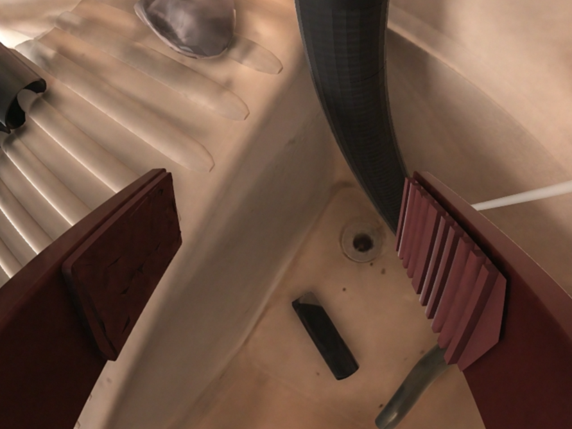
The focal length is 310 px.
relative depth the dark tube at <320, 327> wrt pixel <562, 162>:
22.5 cm
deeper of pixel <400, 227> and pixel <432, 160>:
pixel <432, 160>
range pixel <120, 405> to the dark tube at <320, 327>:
26.4 cm
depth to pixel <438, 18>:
11.6 cm
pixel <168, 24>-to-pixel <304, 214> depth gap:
18.1 cm
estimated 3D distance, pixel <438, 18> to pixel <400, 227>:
11.4 cm
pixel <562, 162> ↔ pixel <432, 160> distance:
10.1 cm
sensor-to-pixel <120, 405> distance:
12.2 cm
